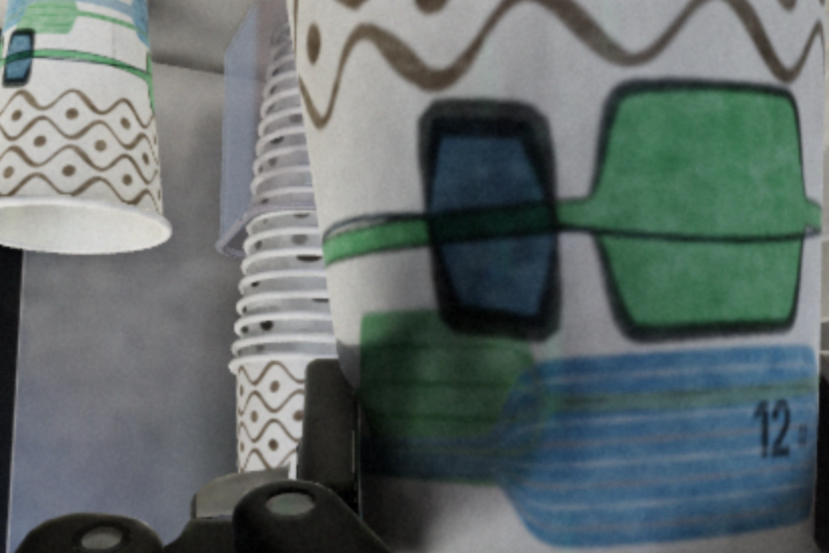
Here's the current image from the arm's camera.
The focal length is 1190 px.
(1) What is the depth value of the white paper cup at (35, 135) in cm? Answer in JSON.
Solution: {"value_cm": 47.8}
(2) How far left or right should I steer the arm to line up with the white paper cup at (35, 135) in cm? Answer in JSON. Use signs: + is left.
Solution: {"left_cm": 15.0}
